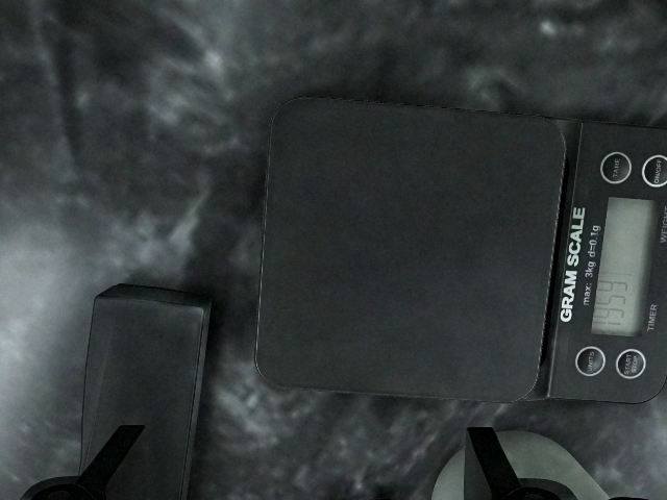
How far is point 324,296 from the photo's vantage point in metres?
0.304

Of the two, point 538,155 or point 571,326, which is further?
point 571,326

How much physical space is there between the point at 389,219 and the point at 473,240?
0.038 meters

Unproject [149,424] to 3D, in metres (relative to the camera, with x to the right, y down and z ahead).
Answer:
(-0.081, 0.077, 0.307)

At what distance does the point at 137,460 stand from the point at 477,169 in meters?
0.185

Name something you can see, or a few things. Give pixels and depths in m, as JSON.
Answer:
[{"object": "black scale", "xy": [496, 264], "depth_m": 0.304}]

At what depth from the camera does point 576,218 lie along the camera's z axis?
317mm

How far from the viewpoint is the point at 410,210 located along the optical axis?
0.300 metres

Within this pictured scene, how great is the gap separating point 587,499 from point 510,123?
0.155 meters

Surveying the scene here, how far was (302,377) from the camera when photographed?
308mm

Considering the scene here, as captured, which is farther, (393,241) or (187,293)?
(187,293)

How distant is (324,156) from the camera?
29.6 centimetres

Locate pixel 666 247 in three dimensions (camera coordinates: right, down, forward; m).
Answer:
(0.152, -0.001, 0.320)

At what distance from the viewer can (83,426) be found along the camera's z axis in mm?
307

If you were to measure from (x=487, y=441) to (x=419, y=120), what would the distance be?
0.508 ft

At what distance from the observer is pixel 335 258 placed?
30.2cm

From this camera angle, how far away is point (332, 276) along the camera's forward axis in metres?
0.303
